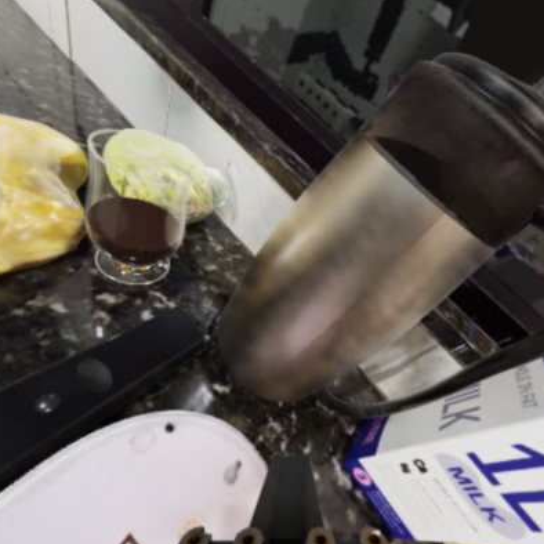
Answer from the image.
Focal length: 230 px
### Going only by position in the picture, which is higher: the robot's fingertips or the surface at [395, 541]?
The robot's fingertips.

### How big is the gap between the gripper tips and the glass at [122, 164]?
26.2cm.

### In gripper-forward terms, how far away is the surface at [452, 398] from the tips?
4.4cm.

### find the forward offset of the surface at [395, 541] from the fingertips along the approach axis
7.6cm.

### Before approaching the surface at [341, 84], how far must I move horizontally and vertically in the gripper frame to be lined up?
5.4cm right, 36.6cm up.

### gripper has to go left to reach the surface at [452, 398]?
Nope.

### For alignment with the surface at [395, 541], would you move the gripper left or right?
Right.

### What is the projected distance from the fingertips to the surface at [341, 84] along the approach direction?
8.1cm.

